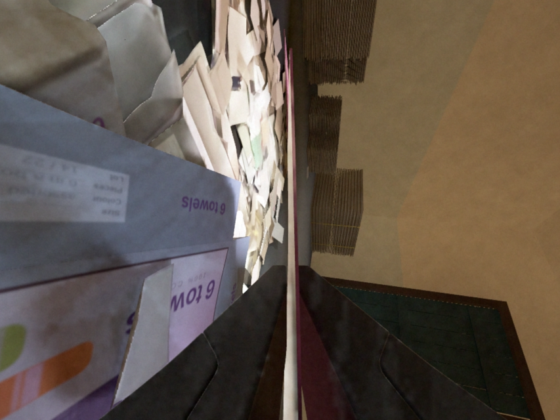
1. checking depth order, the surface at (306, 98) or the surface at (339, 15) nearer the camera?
The surface at (339, 15) is nearer the lens.
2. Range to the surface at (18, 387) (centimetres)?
It's roughly 12.0cm from the lens.
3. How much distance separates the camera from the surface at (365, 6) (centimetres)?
I'd say 112.5cm.
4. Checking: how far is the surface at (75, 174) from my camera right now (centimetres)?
It's 13.4cm away.
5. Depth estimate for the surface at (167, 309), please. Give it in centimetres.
That's 21.4cm.
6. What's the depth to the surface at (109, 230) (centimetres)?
15.5cm or so.
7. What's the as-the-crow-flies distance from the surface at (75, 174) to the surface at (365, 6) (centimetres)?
approx 144.0cm
